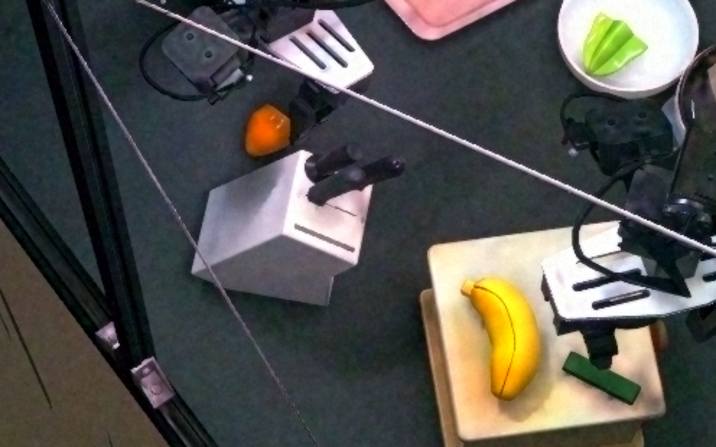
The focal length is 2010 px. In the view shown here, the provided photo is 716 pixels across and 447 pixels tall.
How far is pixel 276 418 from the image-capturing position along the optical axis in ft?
5.06

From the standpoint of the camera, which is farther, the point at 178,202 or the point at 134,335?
the point at 178,202

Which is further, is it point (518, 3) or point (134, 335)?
point (518, 3)

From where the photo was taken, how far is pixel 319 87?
4.872 feet

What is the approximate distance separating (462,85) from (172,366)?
33.7cm

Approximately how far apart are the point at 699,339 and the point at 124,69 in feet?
1.85

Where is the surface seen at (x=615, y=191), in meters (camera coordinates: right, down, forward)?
(0.207, -0.026, 1.622)

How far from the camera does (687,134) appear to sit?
3.731ft

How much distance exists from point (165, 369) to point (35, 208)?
16.7 centimetres

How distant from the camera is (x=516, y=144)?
64.41 inches

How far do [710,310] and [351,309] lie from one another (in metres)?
0.34

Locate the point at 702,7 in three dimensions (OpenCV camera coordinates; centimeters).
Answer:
(28.8, -18.1, 168.8)

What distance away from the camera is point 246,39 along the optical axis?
4.733 ft

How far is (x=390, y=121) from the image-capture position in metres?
1.64

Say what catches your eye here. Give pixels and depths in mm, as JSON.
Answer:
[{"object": "dark green block", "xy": [575, 361], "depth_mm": 1441}, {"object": "toy carrot", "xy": [266, 121], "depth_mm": 1599}, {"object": "toy banana", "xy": [505, 312], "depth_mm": 1425}, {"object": "toy paring knife", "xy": [386, 172], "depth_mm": 1461}, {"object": "toy knife block", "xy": [286, 234], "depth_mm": 1455}]

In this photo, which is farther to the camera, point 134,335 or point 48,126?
point 48,126

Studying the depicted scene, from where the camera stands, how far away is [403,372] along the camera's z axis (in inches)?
61.41

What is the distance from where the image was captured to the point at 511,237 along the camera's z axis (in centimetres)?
148.5
